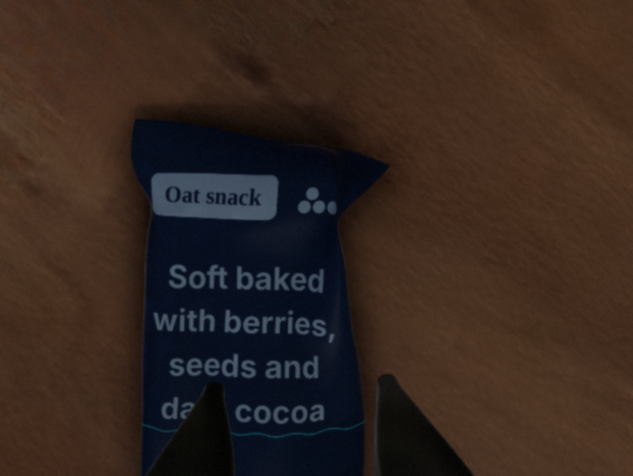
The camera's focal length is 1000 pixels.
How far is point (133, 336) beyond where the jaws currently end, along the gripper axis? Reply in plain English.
In the gripper's forward direction, the gap from the tips to point (133, 336) measures 0.09 meters.

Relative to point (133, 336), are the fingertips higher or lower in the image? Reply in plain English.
In the image, the fingertips appear lower than point (133, 336).

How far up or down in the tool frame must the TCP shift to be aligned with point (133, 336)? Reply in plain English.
The up/down move of the end effector in its own frame that lines it up with point (133, 336) is 0.04 meters down.

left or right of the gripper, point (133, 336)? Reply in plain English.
Compared with the jaws, point (133, 336) is off to the left.

